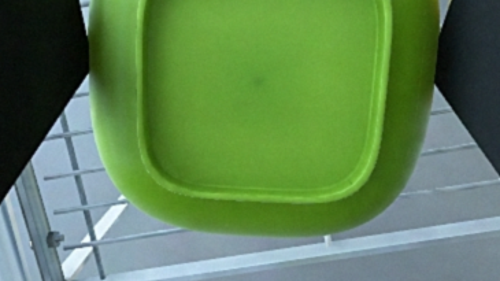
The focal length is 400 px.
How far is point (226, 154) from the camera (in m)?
0.08
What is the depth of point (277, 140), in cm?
8.2
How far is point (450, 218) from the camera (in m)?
0.32
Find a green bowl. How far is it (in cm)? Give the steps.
Location: (200, 81)
Edges: (89, 62), (436, 62)
Span in pixels = 436 - 89 = 347 px
True span ≈ 7.5 cm
Distance from the camera = focal length × true span / span in pixels = 400 × 7.5 / 347 = 8.6 cm
